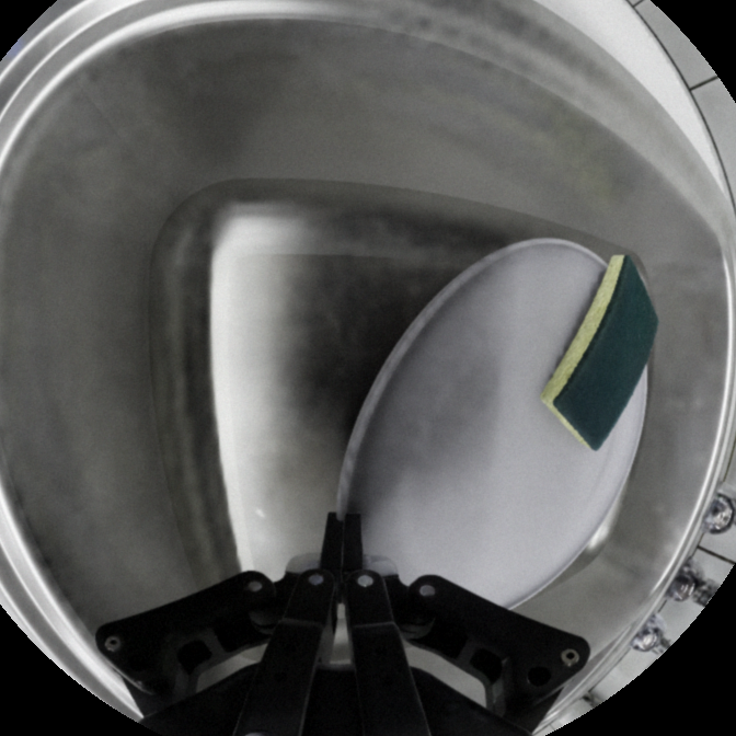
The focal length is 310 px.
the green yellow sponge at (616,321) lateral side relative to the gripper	Right
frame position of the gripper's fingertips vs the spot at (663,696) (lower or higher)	Higher
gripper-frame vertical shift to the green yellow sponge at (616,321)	Up by 0.093 meters
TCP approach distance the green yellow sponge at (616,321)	0.018 meters
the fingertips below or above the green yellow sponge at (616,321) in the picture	Below
